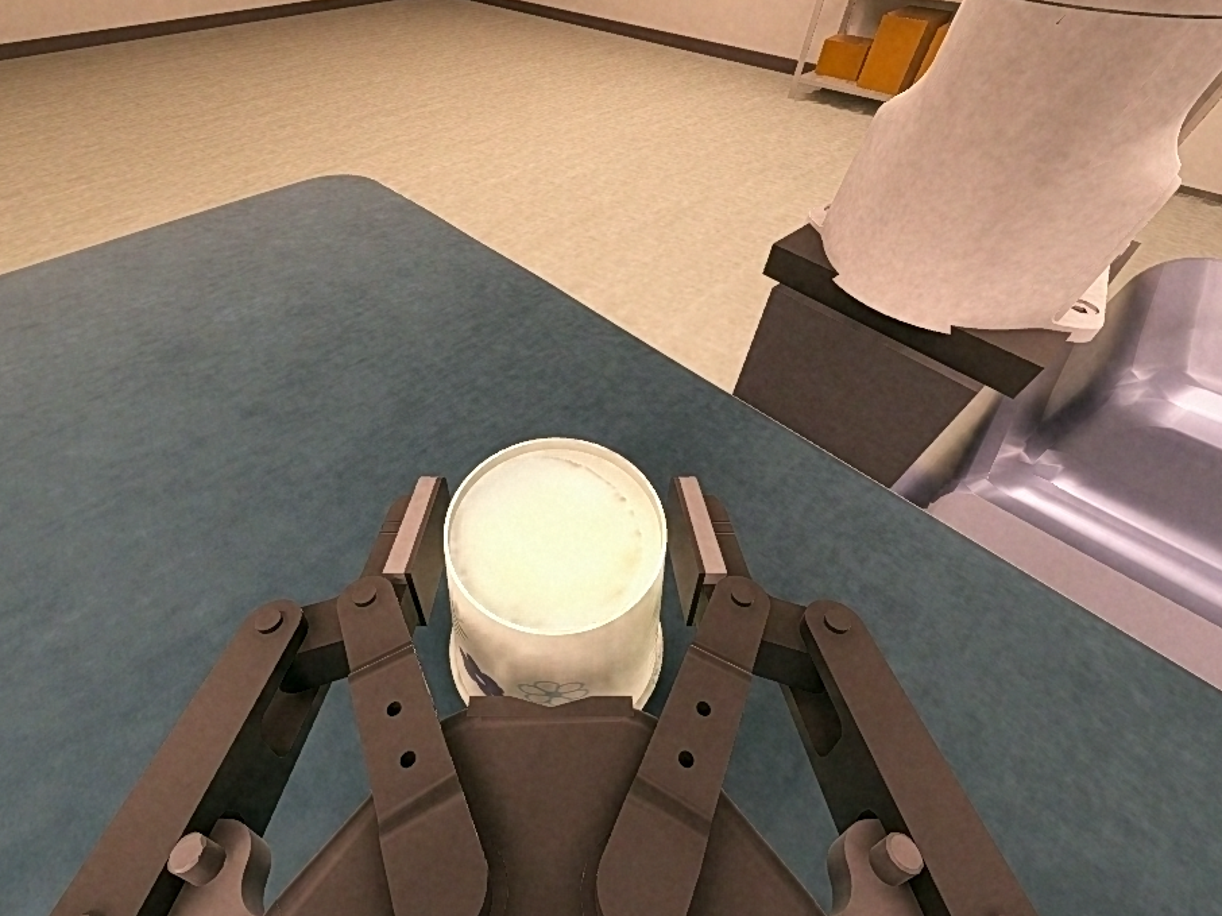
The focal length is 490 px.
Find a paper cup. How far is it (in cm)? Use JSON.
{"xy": [517, 605], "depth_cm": 10.9}
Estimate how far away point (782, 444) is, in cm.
25.2
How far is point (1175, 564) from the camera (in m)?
0.266
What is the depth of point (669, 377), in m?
0.284
